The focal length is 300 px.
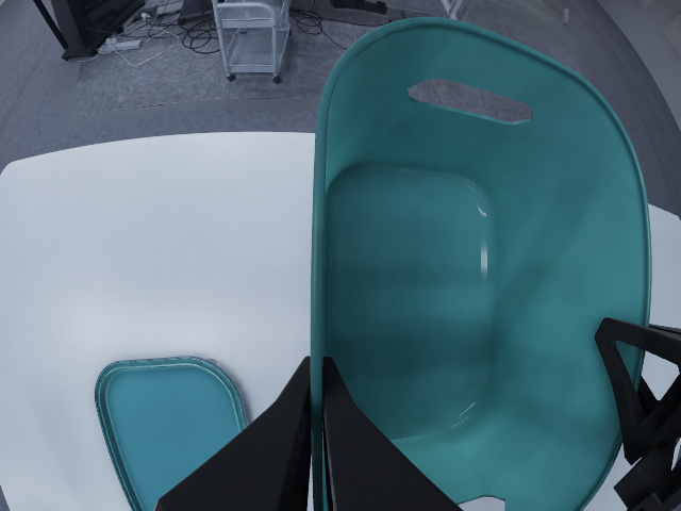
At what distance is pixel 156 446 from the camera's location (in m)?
0.226

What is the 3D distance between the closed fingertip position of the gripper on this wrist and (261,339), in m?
0.184

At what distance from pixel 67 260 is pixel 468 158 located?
43.0 centimetres

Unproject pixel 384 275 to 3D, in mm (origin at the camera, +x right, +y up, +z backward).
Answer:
(33, -15, -223)

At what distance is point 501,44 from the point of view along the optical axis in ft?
0.286

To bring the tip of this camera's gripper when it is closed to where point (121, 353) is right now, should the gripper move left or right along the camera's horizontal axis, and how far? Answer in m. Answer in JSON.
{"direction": "left", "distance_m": 0.222}

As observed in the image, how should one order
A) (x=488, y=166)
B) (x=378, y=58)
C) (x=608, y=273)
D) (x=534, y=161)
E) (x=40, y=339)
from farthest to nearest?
(x=40, y=339)
(x=488, y=166)
(x=534, y=161)
(x=608, y=273)
(x=378, y=58)

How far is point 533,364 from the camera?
0.571 ft

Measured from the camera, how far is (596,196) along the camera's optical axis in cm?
12.8

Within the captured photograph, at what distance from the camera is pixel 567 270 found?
0.500 ft

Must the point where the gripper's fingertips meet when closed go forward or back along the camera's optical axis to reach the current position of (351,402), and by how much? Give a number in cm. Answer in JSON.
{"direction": "back", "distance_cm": 3.6}

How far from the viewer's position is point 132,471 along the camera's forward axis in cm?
21.2

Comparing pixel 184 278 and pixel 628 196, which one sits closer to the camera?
pixel 628 196

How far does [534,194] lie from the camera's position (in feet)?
0.588

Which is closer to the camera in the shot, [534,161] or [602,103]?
[602,103]

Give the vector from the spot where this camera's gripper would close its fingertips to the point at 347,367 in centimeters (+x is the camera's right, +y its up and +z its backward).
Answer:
(1.3, -4.4, -11.2)

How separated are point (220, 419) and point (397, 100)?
0.987 ft

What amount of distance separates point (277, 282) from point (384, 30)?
241 millimetres

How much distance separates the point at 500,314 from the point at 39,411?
0.536m

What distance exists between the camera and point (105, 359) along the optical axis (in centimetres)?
23.8

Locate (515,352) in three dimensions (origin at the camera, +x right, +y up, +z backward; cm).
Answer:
(13.5, -7.5, -19.4)

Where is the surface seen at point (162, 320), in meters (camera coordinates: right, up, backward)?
(-0.179, -0.066, -0.258)

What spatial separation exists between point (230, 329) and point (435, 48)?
0.893 ft

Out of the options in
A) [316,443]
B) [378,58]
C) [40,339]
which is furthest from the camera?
[40,339]

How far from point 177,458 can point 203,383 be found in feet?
0.316

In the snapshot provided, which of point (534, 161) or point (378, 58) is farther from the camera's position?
point (534, 161)

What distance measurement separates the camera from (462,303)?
0.231 meters
